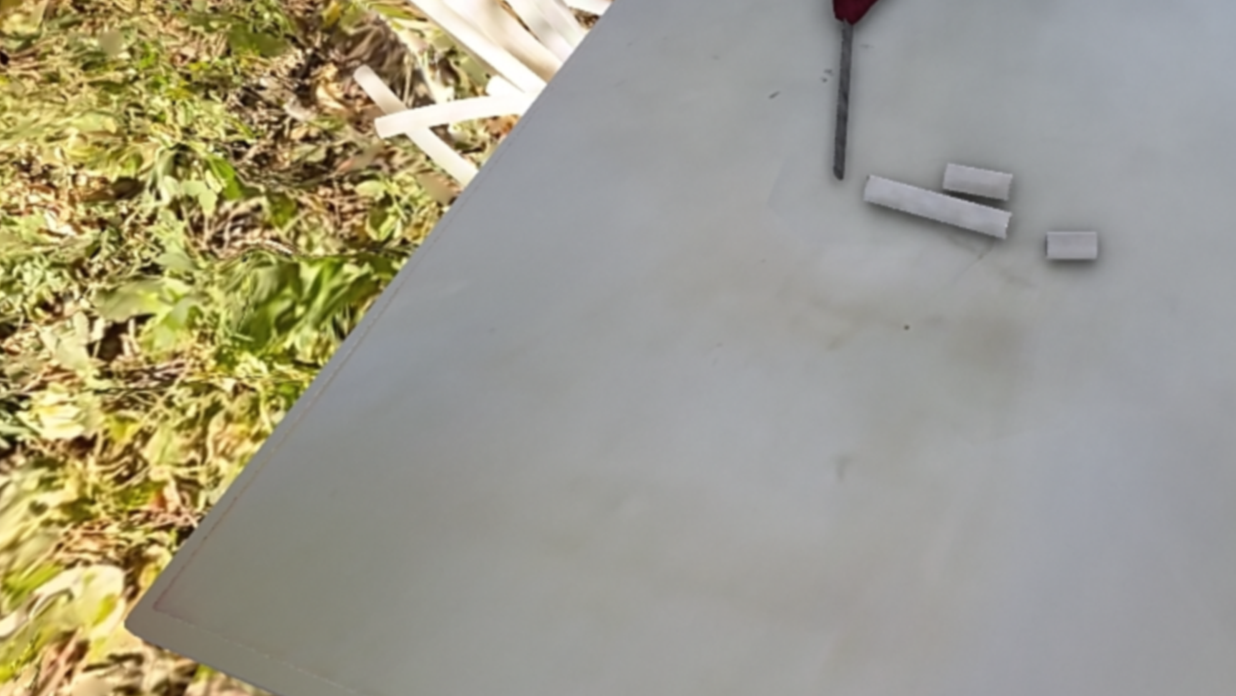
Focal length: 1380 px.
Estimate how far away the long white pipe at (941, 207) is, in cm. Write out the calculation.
Actual span ≈ 11.1 cm
Edge pixels: (864, 187), (1010, 226)
Apparent span = √((1010 − 864)² + (226 − 187)²) = 151 px
Distance from the camera = focal length × actual span / apparent span = 1380 × 11.1 / 151 = 101.4 cm
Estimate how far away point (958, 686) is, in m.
0.814
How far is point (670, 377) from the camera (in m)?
0.972
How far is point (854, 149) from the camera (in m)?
1.086
